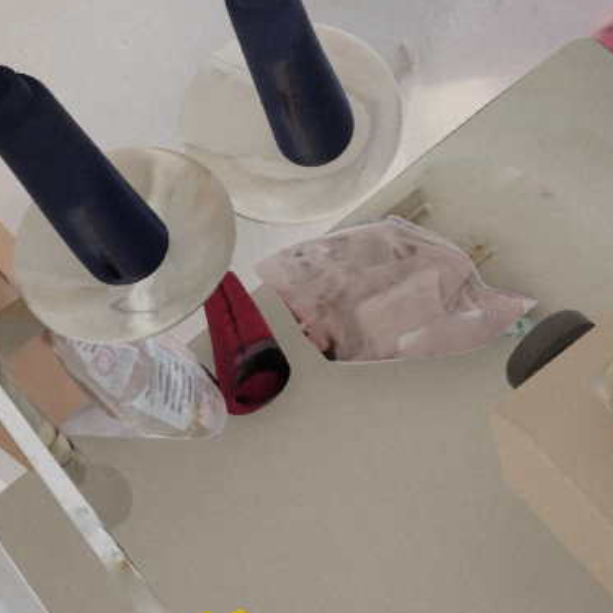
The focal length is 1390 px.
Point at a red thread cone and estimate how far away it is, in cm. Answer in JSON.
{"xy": [234, 321], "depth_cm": 92.5}
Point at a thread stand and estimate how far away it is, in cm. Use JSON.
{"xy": [219, 102], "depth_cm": 76.8}
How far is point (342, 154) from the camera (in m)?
0.75
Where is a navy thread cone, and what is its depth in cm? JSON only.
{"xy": [17, 125], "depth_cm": 61.9}
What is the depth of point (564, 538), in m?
0.83
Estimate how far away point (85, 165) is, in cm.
65.2
